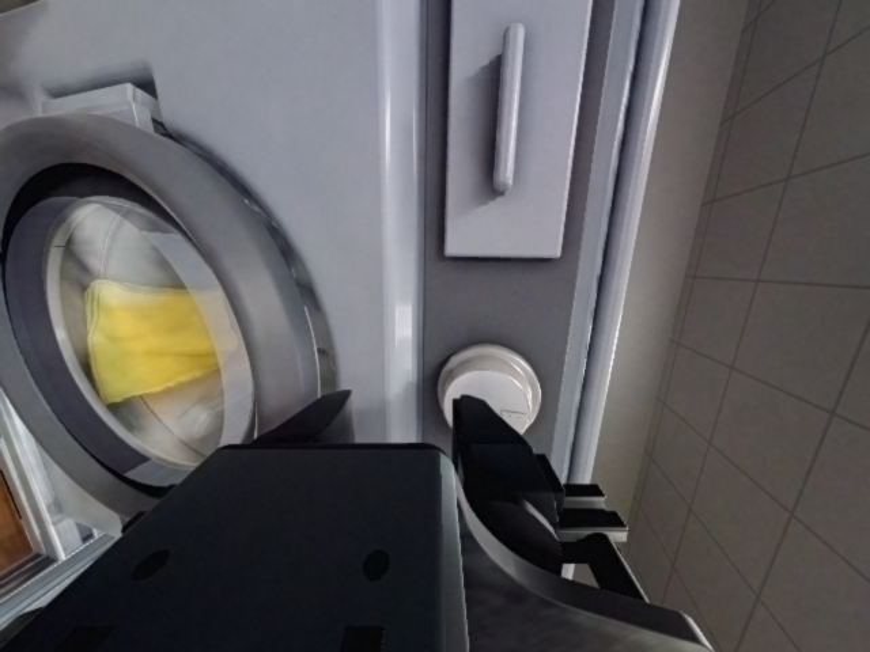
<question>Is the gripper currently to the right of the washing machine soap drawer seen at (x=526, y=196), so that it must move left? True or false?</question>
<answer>false</answer>
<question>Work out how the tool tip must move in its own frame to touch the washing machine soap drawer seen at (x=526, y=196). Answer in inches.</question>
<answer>It's 2.0in to the right, 3.1in up and 1.2in forward in the gripper's frame.</answer>
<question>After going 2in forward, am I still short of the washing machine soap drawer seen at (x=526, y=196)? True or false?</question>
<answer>false</answer>
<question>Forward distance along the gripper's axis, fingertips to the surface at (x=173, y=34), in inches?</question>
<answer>2.5in more.</answer>
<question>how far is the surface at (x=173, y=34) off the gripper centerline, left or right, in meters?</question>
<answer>0.106m to the left or so.</answer>
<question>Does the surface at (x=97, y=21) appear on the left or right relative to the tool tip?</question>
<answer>The surface at (x=97, y=21)? left.</answer>
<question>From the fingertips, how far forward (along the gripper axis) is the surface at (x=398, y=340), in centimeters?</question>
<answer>3.7cm or so.</answer>
